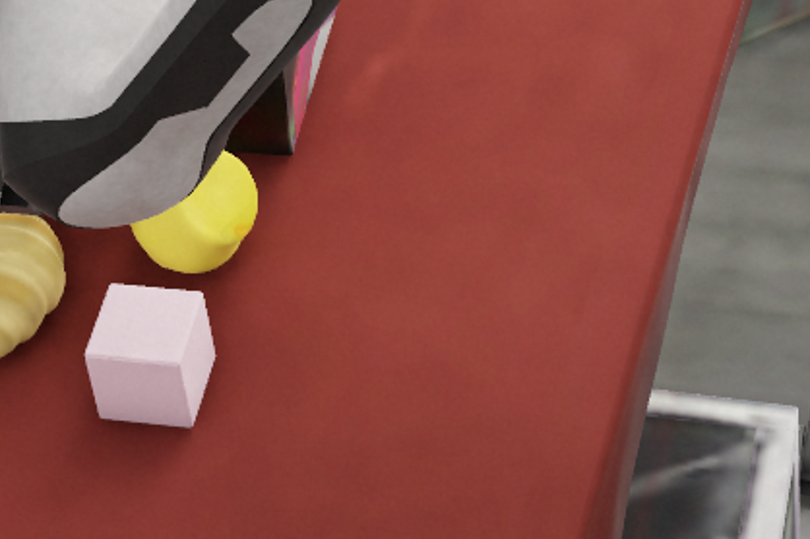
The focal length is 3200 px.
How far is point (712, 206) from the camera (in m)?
2.726
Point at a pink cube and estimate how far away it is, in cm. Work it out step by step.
Pixel: (144, 344)
Endpoints: (143, 422), (156, 287)
Size in the image = √((156 - 143)² + (422 - 287)²) = 136 px
Real size ≈ 6.9 cm
Depth = focal length · real size / size in the image = 3200 · 6.9 / 136 = 162.4 cm
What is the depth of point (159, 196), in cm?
141.9
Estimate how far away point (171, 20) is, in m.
1.320
